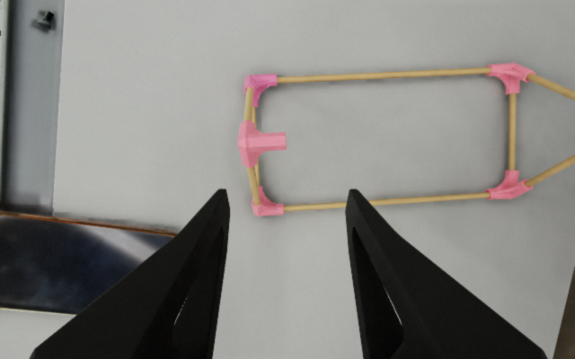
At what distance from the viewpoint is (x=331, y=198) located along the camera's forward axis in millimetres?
255

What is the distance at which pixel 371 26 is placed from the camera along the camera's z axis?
0.793 feet

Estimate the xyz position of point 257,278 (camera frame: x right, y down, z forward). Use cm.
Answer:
(-2.5, 8.4, 25.9)

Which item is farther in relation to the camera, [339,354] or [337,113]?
[339,354]

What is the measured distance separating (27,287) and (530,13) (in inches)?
17.98

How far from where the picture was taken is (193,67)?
0.238 meters

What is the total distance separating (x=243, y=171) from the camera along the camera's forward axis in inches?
9.78

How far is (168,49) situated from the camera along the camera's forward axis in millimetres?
235

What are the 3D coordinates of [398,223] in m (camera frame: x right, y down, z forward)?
(0.095, 0.037, 0.260)

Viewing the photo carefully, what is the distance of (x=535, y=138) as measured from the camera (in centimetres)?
25.9

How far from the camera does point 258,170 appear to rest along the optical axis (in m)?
0.242

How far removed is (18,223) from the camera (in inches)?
9.20

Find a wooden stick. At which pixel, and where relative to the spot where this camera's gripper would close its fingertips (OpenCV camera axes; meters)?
[320, 79], offset (0.025, -0.086, 0.111)

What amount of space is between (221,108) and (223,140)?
0.025m

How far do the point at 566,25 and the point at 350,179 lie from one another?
21.6cm

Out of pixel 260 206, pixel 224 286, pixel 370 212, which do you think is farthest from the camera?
pixel 224 286

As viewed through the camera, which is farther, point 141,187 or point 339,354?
point 339,354

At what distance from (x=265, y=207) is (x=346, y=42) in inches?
5.72
